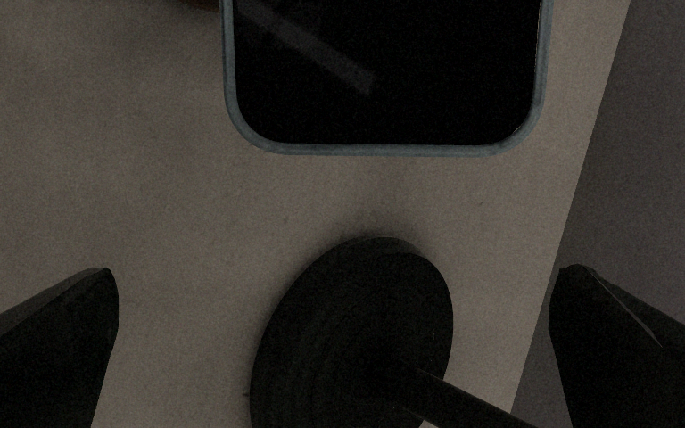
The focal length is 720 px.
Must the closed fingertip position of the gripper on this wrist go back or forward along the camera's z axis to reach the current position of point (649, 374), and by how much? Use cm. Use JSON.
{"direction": "back", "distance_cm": 3.9}

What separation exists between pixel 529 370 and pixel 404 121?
0.408 m

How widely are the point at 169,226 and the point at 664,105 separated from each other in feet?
1.242

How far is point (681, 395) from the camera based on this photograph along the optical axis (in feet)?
0.311

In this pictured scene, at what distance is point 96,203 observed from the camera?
0.221 metres

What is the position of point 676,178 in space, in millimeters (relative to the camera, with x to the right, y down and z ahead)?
(222, -23, 477)

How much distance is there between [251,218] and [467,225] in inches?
5.48

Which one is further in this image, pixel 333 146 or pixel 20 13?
pixel 20 13

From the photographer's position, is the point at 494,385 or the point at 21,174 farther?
the point at 494,385

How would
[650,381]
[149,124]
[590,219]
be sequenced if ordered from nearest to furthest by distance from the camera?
[650,381], [149,124], [590,219]

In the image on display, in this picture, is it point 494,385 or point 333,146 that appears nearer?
point 333,146

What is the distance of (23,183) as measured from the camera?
20.4 cm

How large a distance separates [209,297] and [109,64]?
9.0 cm

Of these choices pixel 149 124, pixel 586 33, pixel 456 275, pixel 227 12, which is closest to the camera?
pixel 227 12

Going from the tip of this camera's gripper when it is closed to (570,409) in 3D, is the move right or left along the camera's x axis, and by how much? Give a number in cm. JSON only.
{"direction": "right", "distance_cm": 4.5}

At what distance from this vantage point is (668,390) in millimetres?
98

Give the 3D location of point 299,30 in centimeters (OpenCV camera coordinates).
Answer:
(-1.0, -4.2, 16.5)

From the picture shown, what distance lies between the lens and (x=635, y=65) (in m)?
0.504

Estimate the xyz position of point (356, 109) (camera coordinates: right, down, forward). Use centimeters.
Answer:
(0.3, -2.5, 17.0)

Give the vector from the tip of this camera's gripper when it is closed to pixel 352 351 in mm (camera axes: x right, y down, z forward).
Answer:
(6, 48, 154)

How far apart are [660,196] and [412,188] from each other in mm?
240

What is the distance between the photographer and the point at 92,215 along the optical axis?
22.1 centimetres

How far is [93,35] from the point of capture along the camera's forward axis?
0.682 feet

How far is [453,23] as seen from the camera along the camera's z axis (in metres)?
0.163

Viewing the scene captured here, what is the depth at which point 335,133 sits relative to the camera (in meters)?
0.172

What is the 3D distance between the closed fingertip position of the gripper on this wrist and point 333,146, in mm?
39

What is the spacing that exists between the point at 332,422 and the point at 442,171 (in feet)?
0.411
